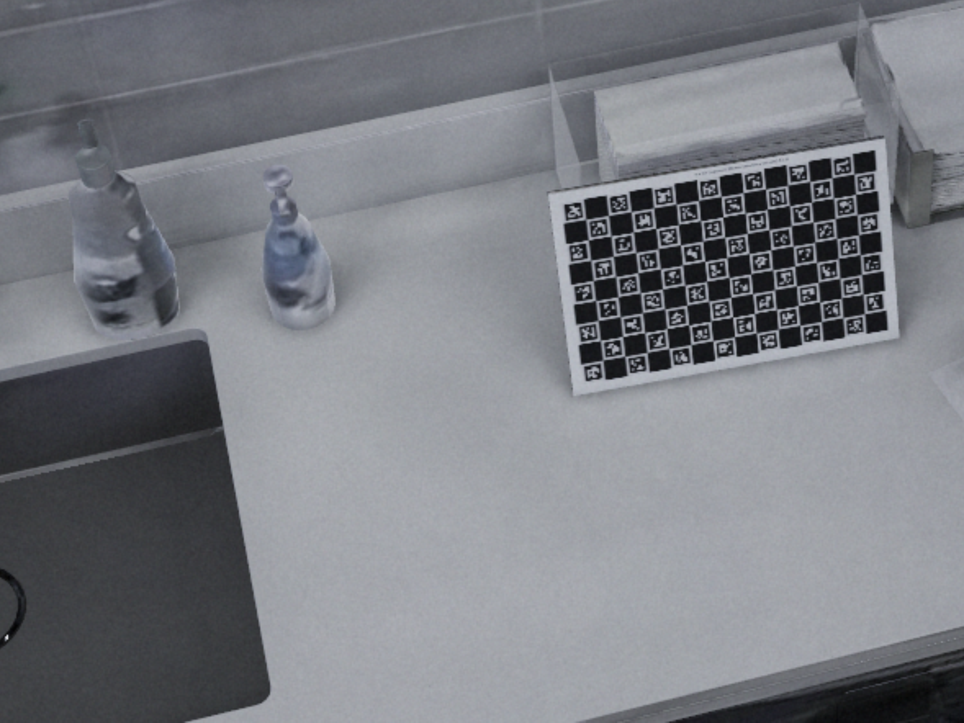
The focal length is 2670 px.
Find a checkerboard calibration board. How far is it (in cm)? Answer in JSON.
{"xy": [758, 228], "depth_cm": 240.8}
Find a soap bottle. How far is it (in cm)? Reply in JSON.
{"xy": [112, 264], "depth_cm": 239.7}
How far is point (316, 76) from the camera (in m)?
2.46
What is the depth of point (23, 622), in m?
2.47
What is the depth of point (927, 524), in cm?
234.8
